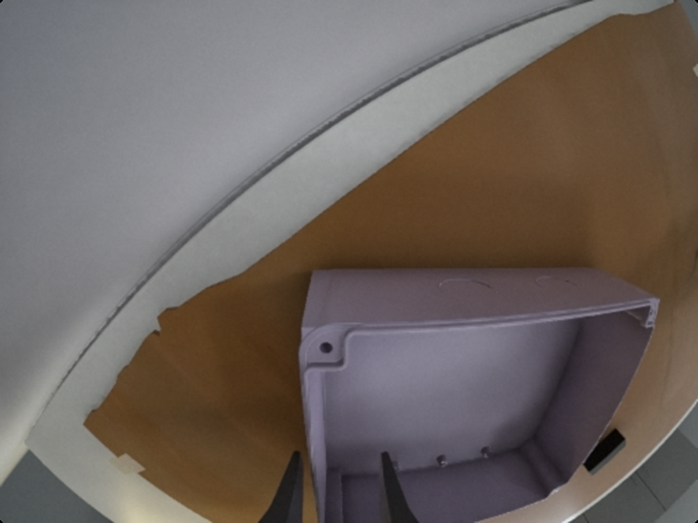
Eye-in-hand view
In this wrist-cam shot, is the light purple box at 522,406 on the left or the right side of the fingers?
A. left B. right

B

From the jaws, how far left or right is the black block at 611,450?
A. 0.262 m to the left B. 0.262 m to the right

B

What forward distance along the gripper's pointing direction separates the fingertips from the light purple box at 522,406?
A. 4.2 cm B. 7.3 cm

A

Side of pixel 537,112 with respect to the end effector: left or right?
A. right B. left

A

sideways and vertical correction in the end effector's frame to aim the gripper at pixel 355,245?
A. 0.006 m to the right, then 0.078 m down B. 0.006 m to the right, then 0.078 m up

B

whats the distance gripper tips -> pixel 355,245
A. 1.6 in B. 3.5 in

B

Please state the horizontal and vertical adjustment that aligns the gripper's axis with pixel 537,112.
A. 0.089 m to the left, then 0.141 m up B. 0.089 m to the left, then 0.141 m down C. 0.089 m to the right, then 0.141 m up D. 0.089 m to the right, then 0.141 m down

C

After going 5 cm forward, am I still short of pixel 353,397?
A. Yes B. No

B

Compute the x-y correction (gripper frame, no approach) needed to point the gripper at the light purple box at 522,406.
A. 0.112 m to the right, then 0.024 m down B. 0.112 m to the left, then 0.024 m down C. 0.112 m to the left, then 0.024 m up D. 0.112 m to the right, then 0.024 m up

A

